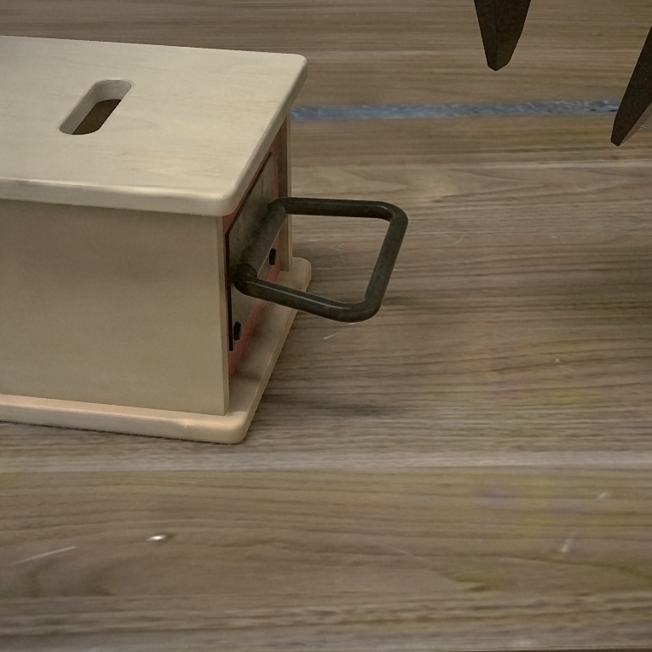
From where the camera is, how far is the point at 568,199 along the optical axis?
0.881 m

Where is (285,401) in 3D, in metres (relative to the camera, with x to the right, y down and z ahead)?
(-0.017, 0.032, 0.711)

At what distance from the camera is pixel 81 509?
0.646m

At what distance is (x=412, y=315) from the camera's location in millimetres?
775

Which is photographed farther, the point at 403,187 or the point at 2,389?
the point at 403,187

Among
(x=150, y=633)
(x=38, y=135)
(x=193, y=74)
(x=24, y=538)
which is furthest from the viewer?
(x=193, y=74)

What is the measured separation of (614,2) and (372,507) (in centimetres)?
60.6

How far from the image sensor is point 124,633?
583 millimetres

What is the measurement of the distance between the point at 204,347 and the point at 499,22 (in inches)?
6.77

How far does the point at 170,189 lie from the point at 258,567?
0.467 ft

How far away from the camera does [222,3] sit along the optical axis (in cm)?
114.9

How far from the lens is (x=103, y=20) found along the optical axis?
1122 millimetres

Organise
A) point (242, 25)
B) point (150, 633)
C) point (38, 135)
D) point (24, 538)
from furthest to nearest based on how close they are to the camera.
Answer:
1. point (242, 25)
2. point (38, 135)
3. point (24, 538)
4. point (150, 633)

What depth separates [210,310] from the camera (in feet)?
2.167

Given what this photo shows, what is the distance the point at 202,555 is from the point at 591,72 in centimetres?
52.1

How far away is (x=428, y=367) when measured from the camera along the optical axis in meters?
0.735

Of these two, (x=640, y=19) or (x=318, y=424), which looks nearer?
(x=318, y=424)

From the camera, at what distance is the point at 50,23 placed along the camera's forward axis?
1.117 meters

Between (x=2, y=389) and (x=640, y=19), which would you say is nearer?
(x=2, y=389)

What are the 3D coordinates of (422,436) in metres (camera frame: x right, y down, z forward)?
(0.039, 0.045, 0.688)

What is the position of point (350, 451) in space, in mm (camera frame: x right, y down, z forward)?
(10, 50, 679)

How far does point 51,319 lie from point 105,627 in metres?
0.144

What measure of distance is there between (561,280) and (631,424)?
4.94 inches
